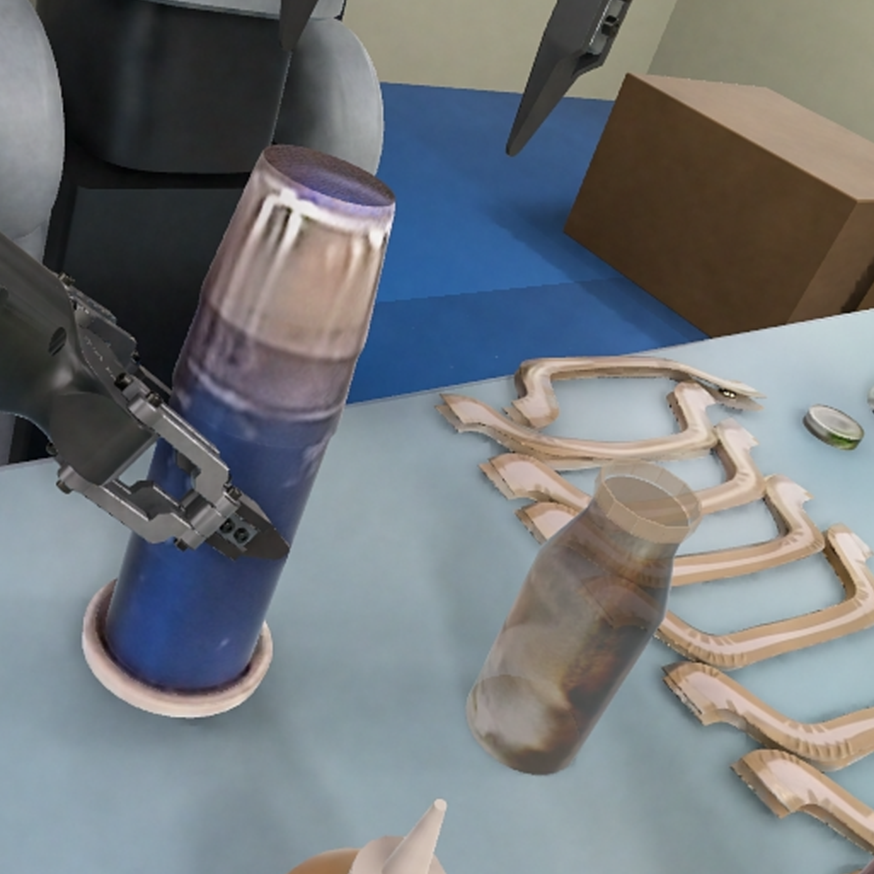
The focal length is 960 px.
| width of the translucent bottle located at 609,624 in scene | 6.2 centimetres. |
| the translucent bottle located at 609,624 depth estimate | 41.6 centimetres. |
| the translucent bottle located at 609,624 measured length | 16.6 centimetres. |
